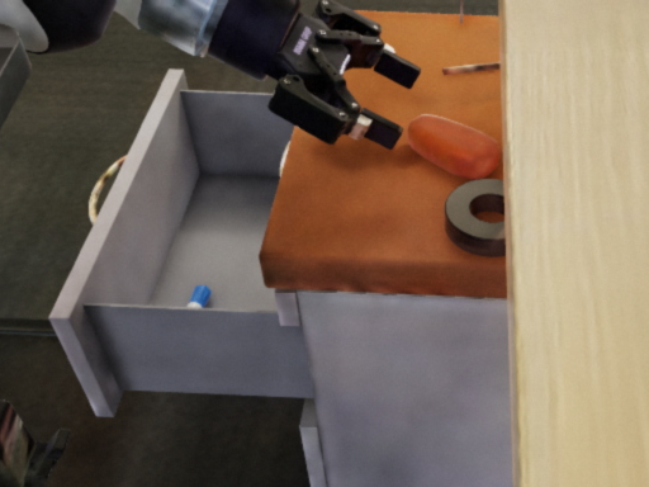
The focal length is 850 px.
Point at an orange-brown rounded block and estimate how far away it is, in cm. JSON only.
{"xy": [455, 155], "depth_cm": 72.4}
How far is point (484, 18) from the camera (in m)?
0.92
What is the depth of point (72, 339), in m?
0.75
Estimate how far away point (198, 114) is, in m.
1.01
